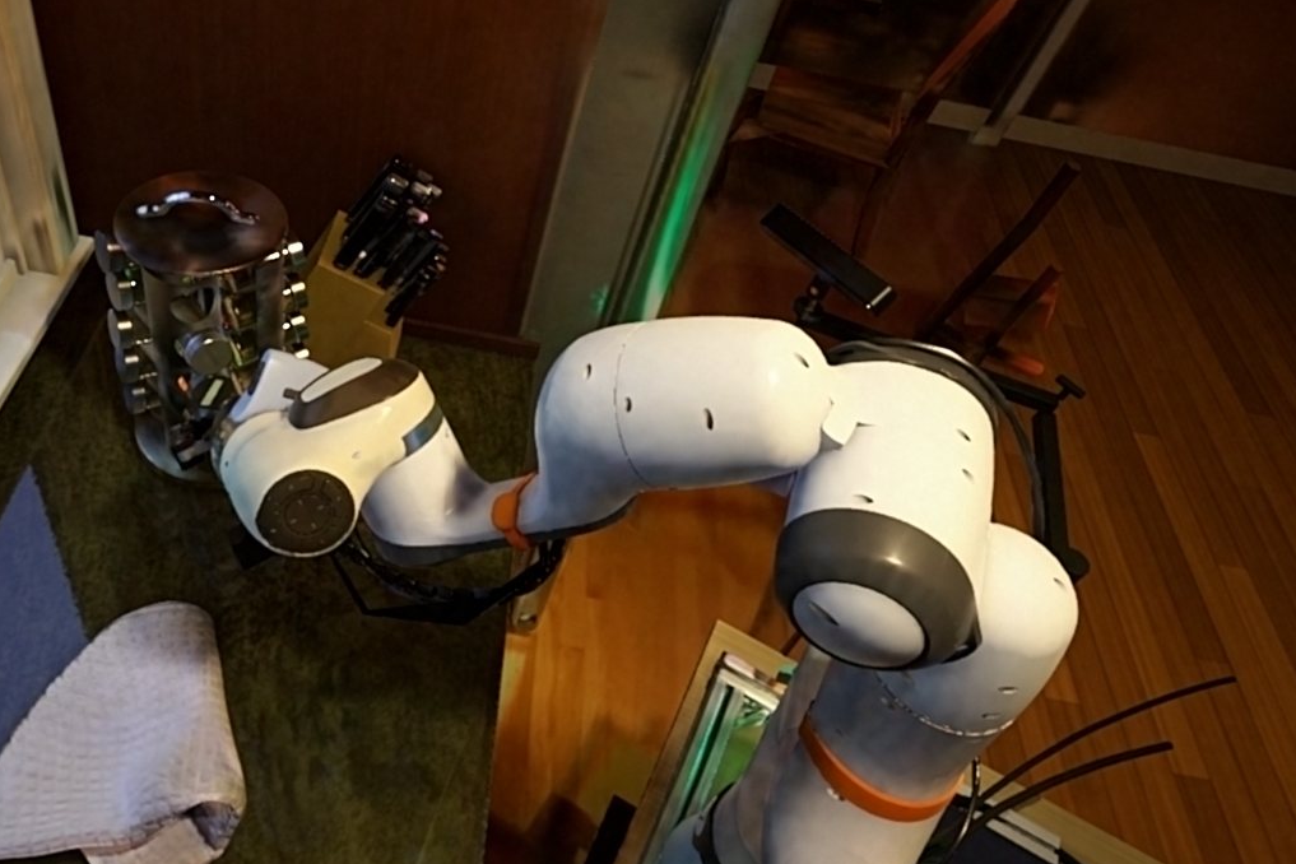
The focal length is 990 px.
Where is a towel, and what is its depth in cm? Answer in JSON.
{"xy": [170, 808], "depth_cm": 86.2}
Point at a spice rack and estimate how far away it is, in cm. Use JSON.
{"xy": [156, 228], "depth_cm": 98.0}
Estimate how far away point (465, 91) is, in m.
1.10
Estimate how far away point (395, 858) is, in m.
0.93
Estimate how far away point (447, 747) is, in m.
1.01
